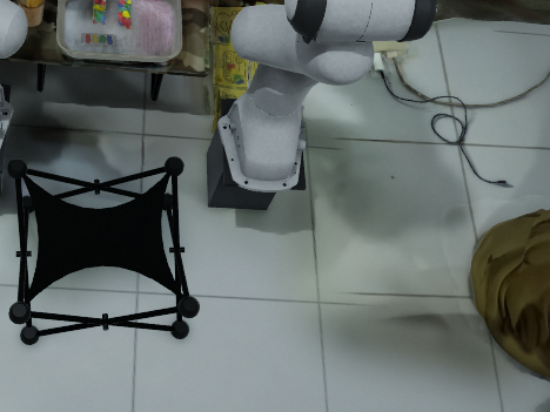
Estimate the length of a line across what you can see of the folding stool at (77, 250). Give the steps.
Actual size ≈ 35.3 cm
Edge pixels: (16, 251), (184, 249)
Size in the image = √((184 − 16)² + (251 − 249)²) = 168 px
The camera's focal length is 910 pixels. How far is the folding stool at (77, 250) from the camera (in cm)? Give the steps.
Distance = focal length × actual size / size in the image = 910 × 35.3 / 168 = 191.2 cm
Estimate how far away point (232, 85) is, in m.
2.280
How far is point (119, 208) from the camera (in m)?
1.849
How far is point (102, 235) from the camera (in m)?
1.830
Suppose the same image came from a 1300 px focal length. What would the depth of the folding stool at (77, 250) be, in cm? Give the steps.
Distance = focal length × actual size / size in the image = 1300 × 35.3 / 168 = 273.2 cm
